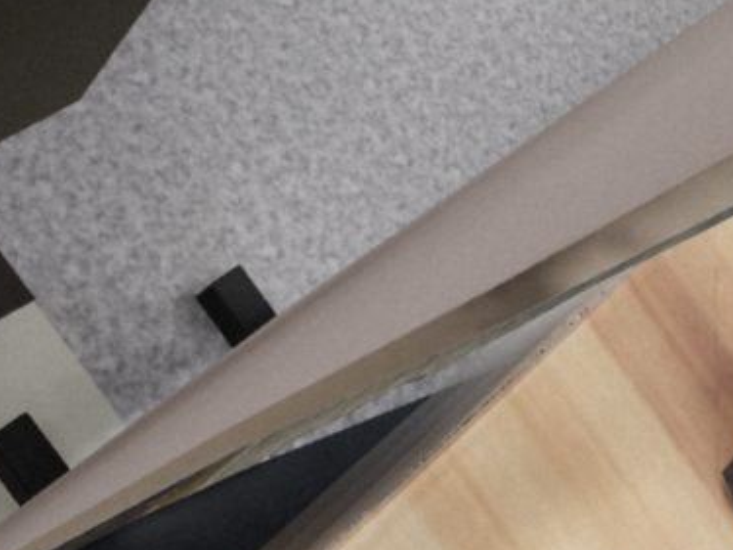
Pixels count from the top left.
Need to know how much deeper point (343, 124) is than point (217, 306).
=> Estimated 139 millimetres.
Which is at a greater distance from the camera, point (532, 81) or point (726, 280)?
=> Point (532, 81) lies farther out.
How far away from the viewer does point (724, 449) sit?
=> It's about 268 millimetres away.
camera to point (190, 40) distance pls
=> 979 millimetres from the camera.
